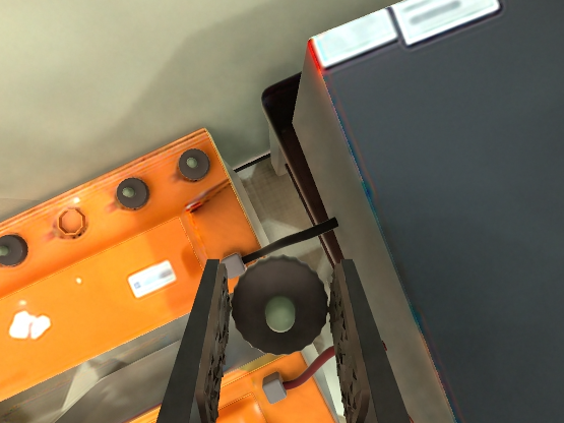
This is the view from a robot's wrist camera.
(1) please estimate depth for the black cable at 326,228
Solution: 29.5 cm.
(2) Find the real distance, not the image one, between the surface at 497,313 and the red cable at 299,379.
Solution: 26.0 cm.
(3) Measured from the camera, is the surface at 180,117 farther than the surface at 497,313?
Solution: Yes.
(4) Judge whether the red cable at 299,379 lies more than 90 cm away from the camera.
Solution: No.
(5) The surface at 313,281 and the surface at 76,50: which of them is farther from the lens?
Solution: The surface at 76,50.
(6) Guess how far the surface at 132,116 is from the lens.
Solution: 30.7 cm.
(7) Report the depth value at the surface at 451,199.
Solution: 17.9 cm.
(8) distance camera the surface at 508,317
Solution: 17.9 cm.
